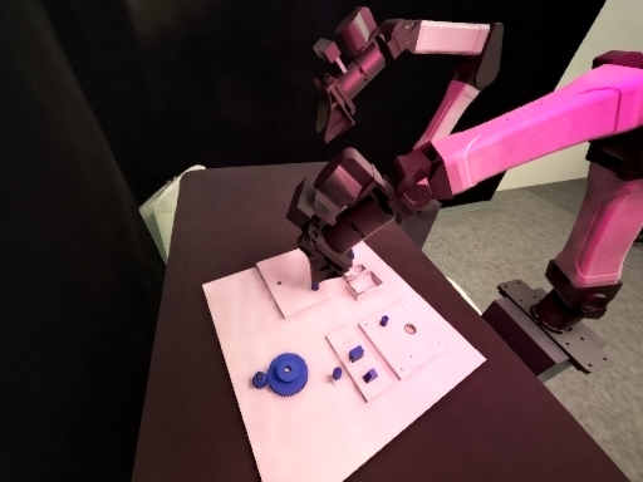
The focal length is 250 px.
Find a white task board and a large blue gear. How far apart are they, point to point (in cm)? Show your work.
White task board: at (337, 427), depth ≈ 34.4 cm
Large blue gear: at (278, 379), depth ≈ 37.6 cm
Offset in the image plane ≈ 9.8 cm
Depth offset = 37.6 - 34.4 = 3.2 cm
Straight-line distance = √(offset in the image plane² + depth offset²) = √(9.8² + 3.2²) = 10.3 cm
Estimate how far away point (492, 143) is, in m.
0.280
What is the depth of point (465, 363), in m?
0.424
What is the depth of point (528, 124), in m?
0.267
